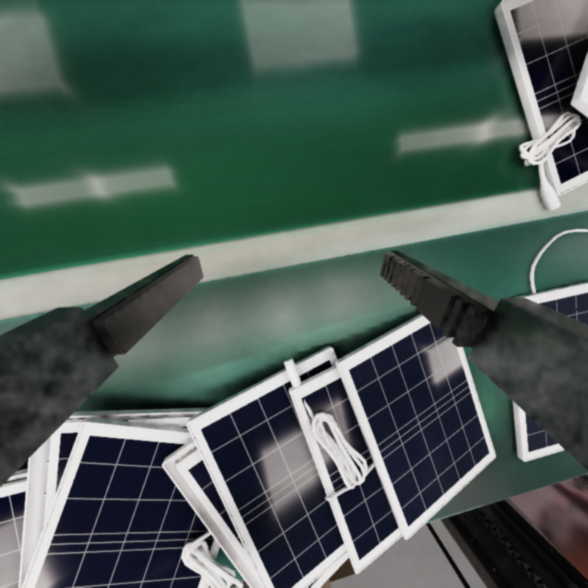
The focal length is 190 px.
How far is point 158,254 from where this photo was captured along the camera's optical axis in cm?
20.3

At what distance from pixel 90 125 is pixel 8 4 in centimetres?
11.8

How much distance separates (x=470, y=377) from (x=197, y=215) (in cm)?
37.7

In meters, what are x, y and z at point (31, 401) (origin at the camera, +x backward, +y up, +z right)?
(-0.036, -0.020, -0.049)

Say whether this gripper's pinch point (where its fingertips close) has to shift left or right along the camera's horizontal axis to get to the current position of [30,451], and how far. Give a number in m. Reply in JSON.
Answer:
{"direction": "left", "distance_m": 0.048}

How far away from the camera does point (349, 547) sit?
0.677 ft

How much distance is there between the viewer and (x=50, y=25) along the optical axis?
0.592 feet

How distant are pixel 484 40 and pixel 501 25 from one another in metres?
0.017

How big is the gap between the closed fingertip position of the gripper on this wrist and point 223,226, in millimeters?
147

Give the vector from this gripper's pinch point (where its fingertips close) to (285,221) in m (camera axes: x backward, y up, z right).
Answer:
(-0.117, 0.066, -0.008)

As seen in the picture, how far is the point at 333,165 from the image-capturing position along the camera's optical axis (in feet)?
0.705

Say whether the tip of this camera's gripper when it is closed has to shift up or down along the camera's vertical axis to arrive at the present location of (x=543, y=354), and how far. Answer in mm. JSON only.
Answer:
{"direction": "down", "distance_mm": 27}

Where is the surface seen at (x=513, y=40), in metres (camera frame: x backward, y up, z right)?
(-0.213, 0.281, 0.243)

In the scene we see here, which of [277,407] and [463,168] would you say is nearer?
[277,407]

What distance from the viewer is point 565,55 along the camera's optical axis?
220 mm

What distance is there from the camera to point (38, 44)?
181 mm

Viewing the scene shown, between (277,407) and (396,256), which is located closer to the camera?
(396,256)

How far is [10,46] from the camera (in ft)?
0.587

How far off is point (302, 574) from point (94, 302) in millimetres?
361

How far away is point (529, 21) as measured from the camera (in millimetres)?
213

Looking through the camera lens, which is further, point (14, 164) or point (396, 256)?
point (14, 164)

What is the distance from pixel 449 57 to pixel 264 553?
22.41 inches

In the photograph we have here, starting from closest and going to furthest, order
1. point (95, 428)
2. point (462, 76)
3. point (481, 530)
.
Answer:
point (95, 428), point (462, 76), point (481, 530)

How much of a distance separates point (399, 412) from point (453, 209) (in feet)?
0.804

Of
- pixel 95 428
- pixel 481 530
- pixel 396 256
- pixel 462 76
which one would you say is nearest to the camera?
pixel 396 256

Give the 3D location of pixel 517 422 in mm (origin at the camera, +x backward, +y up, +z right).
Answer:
(-254, -170, 297)

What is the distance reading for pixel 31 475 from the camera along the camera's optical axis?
0.175 metres
